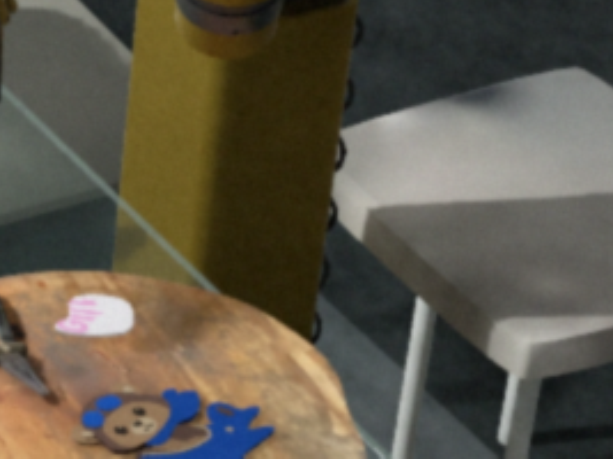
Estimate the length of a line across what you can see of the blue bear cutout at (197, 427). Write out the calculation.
Actual size ≈ 13.5 cm
Edges: (80, 415), (270, 435)
Apparent size = sqrt((270 - 80)^2 + (435 - 415)^2) = 191 px
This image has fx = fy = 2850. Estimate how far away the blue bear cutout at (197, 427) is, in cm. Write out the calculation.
Distance = focal length * actual size / apparent size = 2850 * 13.5 / 191 = 201.4 cm
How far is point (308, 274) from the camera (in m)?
2.823
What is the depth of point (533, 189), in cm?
305.2
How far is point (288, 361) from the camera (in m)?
2.101
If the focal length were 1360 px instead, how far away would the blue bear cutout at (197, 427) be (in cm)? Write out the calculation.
Distance = focal length * actual size / apparent size = 1360 * 13.5 / 191 = 96.1 cm
